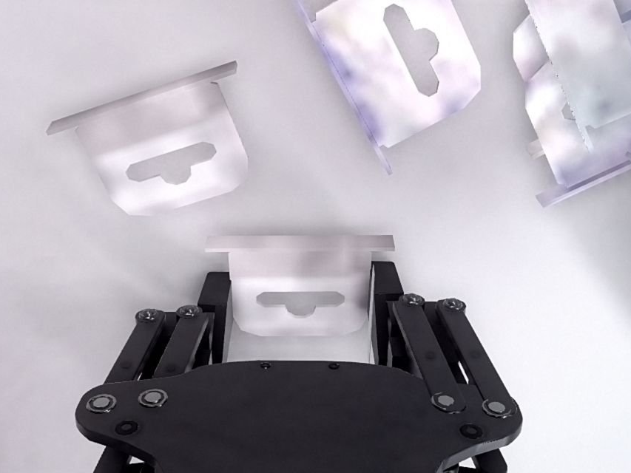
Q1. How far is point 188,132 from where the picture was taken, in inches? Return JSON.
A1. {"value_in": 8.0}

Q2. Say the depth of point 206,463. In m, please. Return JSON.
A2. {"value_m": 0.142}

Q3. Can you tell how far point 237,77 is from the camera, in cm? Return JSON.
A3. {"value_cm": 20.0}

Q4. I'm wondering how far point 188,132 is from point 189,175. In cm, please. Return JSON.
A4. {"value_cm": 1.4}

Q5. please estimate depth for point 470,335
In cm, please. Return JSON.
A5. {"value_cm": 18.3}

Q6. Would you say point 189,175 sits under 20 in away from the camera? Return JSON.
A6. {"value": true}

